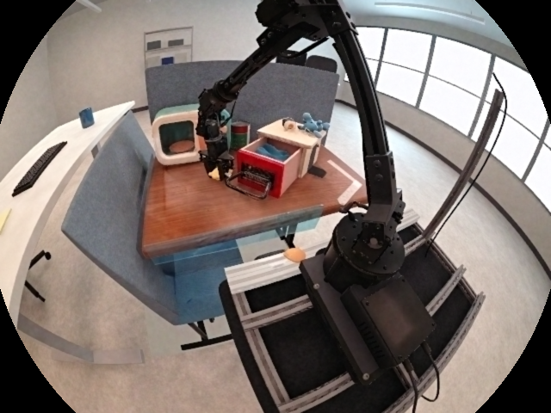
(1) distance from camera to the wooden drawer box near (277,131) (cm)? Format: JSON
Solution: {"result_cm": 48.4}
(2) How far off is the desk mug near (86,120) from whoever took this picture (cm)? Format: JSON
Solution: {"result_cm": 60.8}
(3) Need the camera-distance difference: the surface at (89,128) minus the blue plush elephant toy near (311,124). I need it in cm. Format: JSON
Solution: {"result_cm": 14.3}
(4) From this vantage point, how far off is the surface at (199,185) (cm)? Format: JSON
Solution: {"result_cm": 44.6}
(5) Estimate the camera's range to the computer keyboard near (58,150). I need it in cm. Format: JSON
Solution: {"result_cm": 42.8}
